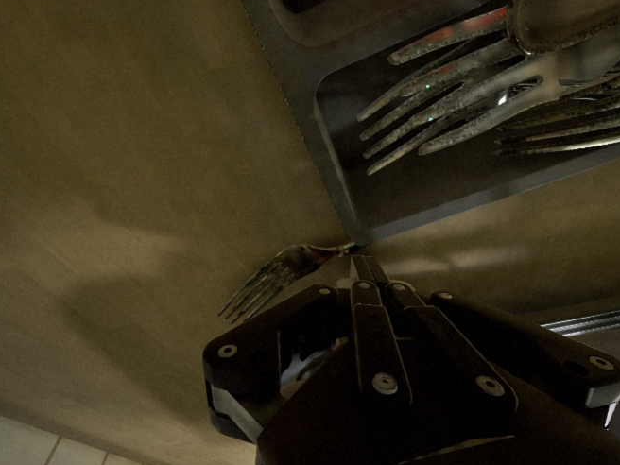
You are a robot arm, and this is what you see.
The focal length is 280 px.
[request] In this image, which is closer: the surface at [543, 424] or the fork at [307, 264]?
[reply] The surface at [543, 424].
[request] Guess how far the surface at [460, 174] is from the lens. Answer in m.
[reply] 0.10 m.
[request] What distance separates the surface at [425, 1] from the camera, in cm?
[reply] 6 cm.
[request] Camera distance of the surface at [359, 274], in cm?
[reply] 14 cm.
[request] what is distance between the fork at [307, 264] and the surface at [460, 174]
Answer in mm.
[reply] 98 mm.
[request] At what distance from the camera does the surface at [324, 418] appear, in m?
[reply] 0.06 m.
